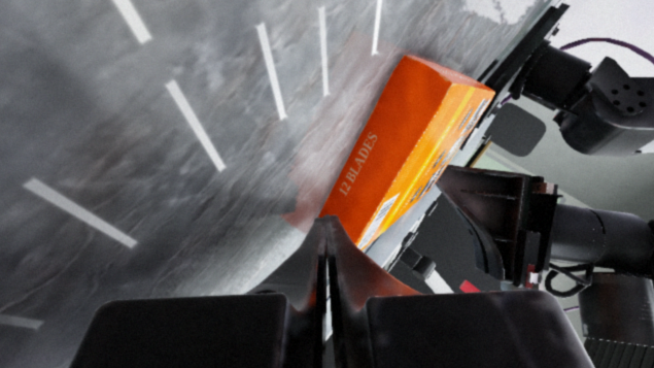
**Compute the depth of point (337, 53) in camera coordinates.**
approx. 9.3 centimetres

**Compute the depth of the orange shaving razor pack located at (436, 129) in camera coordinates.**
approx. 14.5 centimetres

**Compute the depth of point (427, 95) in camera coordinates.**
approx. 12.6 centimetres

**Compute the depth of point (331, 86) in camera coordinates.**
approx. 10.2 centimetres

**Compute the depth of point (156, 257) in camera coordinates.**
approx. 8.4 centimetres

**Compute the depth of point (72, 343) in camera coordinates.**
approx. 7.9 centimetres

